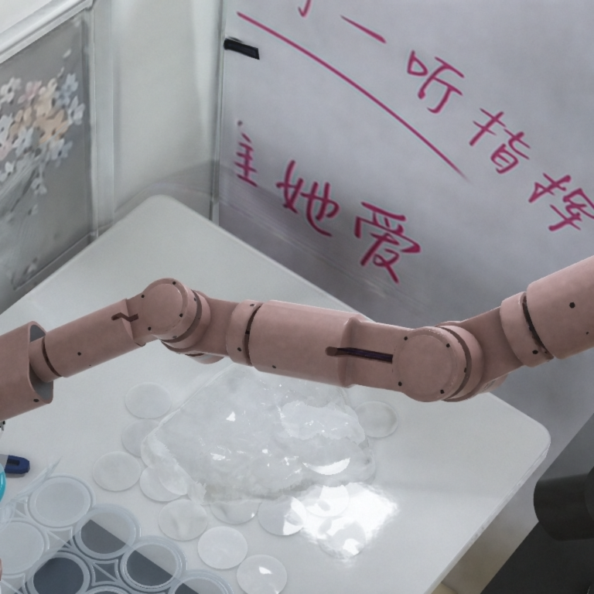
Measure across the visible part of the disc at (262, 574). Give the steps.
Physical size ≈ 5.3 cm
Edges: (236, 574), (286, 574)
Apparent size = 286 - 236 = 50 px
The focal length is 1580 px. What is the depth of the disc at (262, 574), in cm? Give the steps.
Depth = focal length · physical size / apparent size = 1580 · 5.3 / 50 = 167.5 cm
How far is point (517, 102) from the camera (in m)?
1.731
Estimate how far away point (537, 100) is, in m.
1.710
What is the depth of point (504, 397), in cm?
210.6
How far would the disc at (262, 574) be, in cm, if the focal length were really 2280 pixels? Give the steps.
Depth = focal length · physical size / apparent size = 2280 · 5.3 / 50 = 241.7 cm
